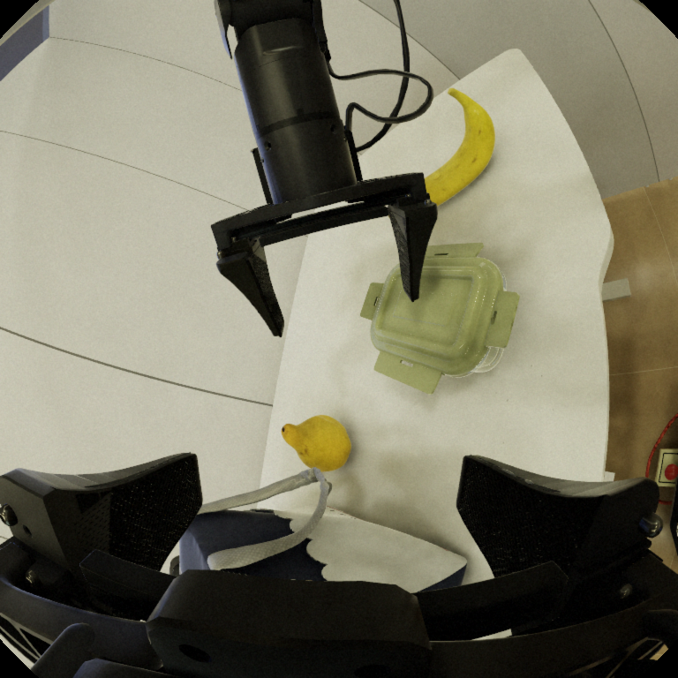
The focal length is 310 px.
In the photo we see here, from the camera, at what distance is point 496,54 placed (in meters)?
0.440

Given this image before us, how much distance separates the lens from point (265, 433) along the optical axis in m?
0.620

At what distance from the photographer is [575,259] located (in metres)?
0.206

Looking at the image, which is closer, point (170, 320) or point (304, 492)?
point (304, 492)

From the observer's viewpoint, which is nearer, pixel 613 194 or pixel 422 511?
pixel 422 511

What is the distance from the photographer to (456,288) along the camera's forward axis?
0.237 m

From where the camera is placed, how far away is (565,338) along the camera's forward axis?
202mm

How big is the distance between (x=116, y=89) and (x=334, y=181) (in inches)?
32.93

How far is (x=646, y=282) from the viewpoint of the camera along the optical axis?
23.55 inches

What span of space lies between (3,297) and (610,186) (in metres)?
1.633

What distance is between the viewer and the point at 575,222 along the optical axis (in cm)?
20.9

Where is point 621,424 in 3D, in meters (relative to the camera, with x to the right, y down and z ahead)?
(0.788, 0.238, 0.596)

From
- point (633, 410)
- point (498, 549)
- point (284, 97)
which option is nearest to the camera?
point (498, 549)

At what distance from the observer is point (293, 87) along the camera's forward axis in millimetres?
133

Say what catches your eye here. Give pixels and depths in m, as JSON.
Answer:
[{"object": "clear lunch box", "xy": [493, 358], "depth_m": 0.233}, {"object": "yellow banana", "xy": [455, 168], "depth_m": 0.308}, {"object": "yellow pear", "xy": [331, 441], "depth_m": 0.356}]

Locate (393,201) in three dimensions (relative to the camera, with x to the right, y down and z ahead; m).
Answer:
(0.037, -0.093, 0.195)

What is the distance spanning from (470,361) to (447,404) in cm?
8.6

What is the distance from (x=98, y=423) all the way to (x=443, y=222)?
2.117ft
